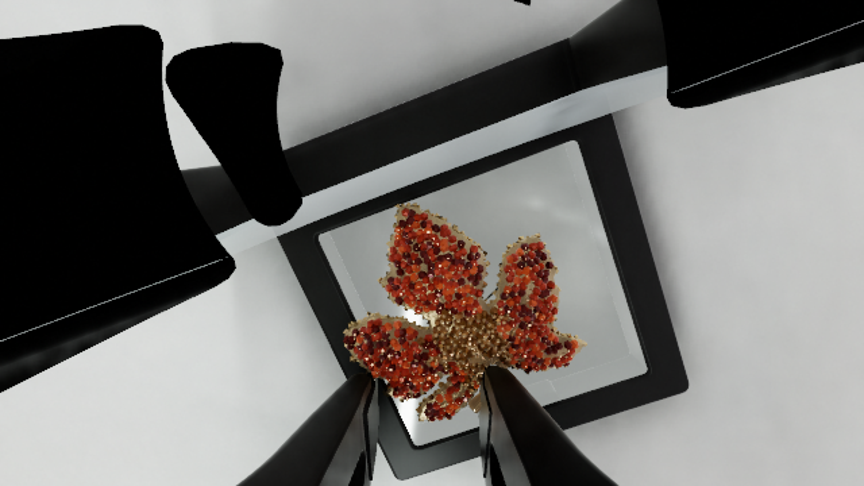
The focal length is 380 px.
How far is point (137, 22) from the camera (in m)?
0.078
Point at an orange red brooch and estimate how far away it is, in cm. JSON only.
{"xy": [443, 265], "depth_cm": 7.1}
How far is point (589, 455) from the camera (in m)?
0.099
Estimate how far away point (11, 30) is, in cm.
7.8
